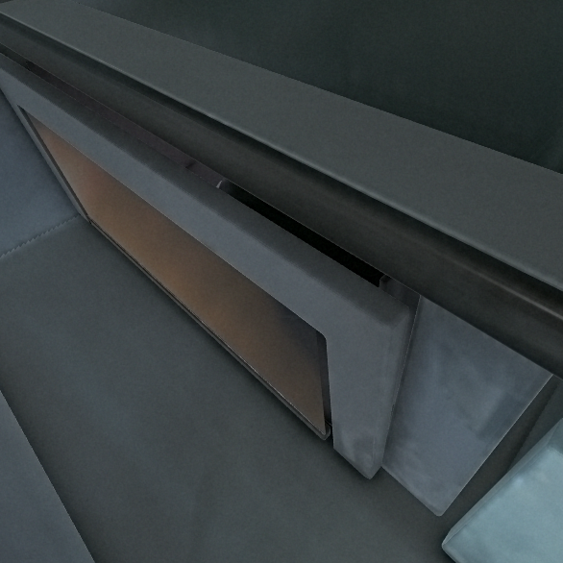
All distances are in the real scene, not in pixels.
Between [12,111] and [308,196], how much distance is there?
35.6 centimetres

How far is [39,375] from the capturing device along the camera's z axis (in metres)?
0.338

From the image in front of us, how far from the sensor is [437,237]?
0.117 meters

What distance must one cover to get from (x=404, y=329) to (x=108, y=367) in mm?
268

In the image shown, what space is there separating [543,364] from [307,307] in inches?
3.28

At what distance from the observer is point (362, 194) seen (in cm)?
13.2

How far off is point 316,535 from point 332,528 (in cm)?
1.0

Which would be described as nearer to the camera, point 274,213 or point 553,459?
point 553,459

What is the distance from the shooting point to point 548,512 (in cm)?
12.6

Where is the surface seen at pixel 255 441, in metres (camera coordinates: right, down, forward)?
(-0.017, 0.107, 0.287)

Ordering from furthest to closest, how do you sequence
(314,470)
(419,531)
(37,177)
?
(37,177) → (314,470) → (419,531)

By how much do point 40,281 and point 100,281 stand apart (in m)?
0.059

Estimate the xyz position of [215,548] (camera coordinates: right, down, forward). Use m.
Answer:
(-0.037, 0.153, 0.250)

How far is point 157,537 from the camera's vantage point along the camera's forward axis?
25.7 centimetres

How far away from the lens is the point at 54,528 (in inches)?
8.23

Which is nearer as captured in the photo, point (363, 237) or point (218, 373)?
point (363, 237)

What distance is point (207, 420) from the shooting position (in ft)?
0.984

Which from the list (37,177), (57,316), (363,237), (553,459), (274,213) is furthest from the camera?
(37,177)

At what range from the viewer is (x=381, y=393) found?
0.167 meters

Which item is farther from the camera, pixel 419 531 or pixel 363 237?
pixel 419 531

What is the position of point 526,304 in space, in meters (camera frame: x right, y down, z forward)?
(0.062, 0.006, 0.103)

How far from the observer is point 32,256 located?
430 millimetres

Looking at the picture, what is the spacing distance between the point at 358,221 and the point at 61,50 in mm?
226
